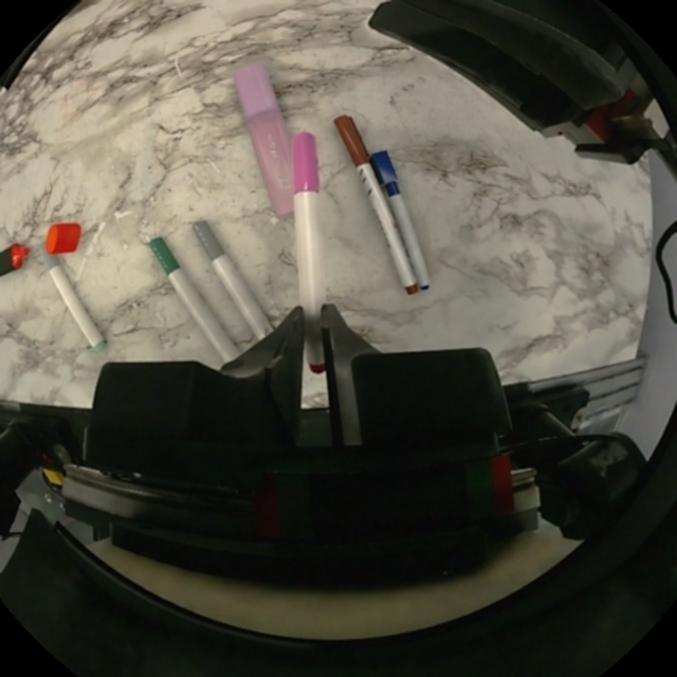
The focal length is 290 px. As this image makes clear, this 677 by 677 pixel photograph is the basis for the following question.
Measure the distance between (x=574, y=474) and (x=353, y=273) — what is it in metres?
0.222

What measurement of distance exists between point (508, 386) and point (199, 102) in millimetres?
372

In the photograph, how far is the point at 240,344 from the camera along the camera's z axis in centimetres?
22.1

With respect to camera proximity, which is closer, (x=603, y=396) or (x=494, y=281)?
(x=494, y=281)

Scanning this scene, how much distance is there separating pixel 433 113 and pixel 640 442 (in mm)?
579

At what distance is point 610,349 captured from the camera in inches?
10.51

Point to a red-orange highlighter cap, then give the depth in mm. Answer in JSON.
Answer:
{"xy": [69, 235], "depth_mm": 159}

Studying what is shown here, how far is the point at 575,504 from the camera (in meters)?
0.134

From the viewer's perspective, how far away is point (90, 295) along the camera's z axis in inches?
7.58

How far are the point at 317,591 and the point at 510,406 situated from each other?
0.282 m

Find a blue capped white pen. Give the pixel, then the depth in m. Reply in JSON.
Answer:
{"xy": [384, 164], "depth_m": 0.176}

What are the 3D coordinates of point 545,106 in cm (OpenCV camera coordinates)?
(7.7, -8.6, 6.5)

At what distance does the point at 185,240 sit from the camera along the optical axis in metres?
0.191

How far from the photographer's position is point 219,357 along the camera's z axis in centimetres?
22.2

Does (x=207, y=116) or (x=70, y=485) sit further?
(x=207, y=116)

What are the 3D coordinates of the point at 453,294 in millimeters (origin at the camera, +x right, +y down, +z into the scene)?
(93, -36, 224)

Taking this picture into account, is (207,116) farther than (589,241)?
No

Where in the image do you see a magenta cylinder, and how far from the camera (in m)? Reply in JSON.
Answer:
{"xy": [308, 154], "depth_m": 0.118}

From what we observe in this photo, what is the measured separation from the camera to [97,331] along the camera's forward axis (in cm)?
20.0

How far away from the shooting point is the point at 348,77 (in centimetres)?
16.2
